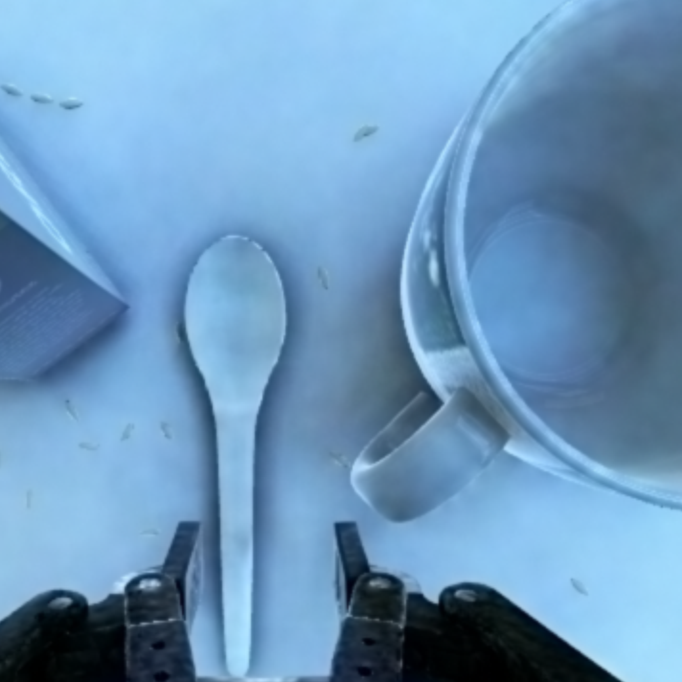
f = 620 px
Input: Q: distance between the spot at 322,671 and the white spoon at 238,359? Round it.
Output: 11cm
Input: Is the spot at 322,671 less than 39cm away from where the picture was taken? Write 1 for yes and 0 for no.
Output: 1
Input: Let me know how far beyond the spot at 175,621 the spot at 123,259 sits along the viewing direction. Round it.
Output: 10cm
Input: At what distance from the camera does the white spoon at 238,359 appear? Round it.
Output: 21cm
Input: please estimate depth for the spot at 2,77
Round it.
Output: 22cm
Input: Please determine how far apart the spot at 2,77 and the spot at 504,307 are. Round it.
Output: 19cm
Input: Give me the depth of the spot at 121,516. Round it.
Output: 21cm
